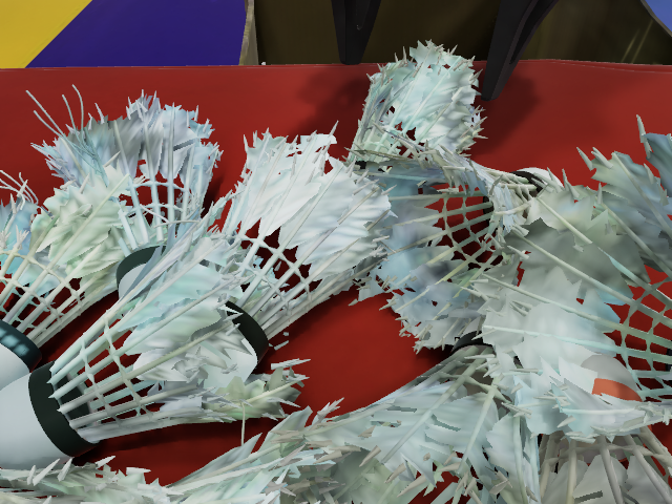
Which is farther from the spot the photo was taken from, the point at 526,101 or the point at 500,194? point at 526,101
depth of the point at 539,212
Report lengths in cm. Number only. 15.7
Can you see whether the point at 181,453 or the point at 108,102 is farther from the camera? point at 108,102
